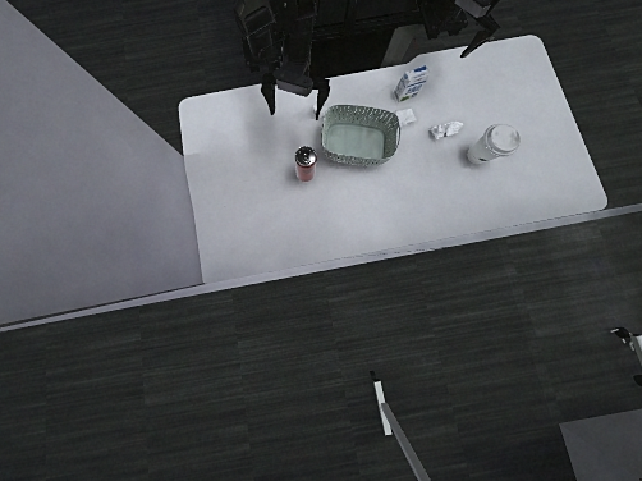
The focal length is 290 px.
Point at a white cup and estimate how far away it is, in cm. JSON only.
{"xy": [487, 149], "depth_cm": 76.2}
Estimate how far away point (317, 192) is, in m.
0.869
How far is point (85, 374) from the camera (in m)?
1.480
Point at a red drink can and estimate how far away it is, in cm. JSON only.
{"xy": [308, 170], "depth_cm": 76.7}
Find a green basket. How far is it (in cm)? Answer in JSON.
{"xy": [343, 147], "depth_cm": 89.2}
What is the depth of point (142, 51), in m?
1.853
